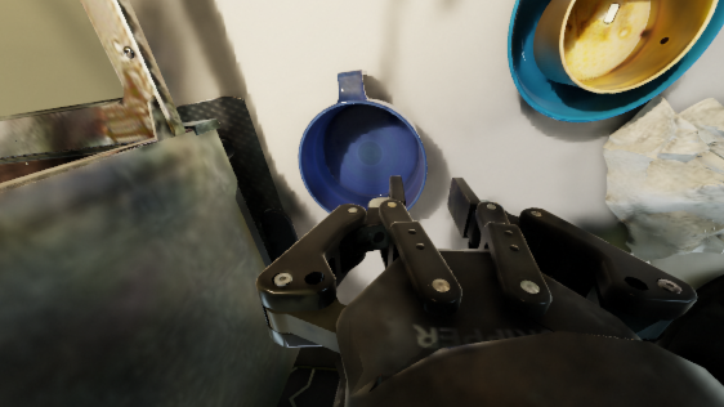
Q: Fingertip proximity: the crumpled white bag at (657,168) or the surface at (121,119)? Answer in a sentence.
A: It would be the crumpled white bag.
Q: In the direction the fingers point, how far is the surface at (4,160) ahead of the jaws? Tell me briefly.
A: Close to 0.074 meters.
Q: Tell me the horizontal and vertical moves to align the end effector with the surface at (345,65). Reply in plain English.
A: 0.057 meters to the left and 0.068 meters up in the tool frame.
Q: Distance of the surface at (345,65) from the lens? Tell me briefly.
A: Maybe 0.224 meters.
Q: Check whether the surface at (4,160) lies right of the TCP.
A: No.
